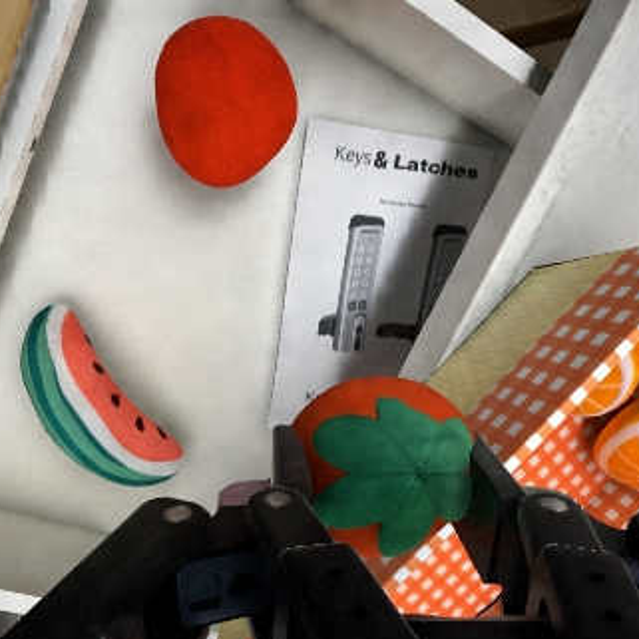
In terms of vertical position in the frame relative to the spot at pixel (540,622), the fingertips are further up.
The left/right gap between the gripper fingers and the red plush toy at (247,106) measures 32 mm left.
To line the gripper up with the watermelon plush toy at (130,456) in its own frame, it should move 106 mm left and 98 mm down.
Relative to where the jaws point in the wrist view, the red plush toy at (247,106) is 96 mm up.
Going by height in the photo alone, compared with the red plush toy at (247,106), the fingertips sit lower.
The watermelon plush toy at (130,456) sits 399 mm from the camera.
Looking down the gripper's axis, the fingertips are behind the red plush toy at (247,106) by 196 mm.
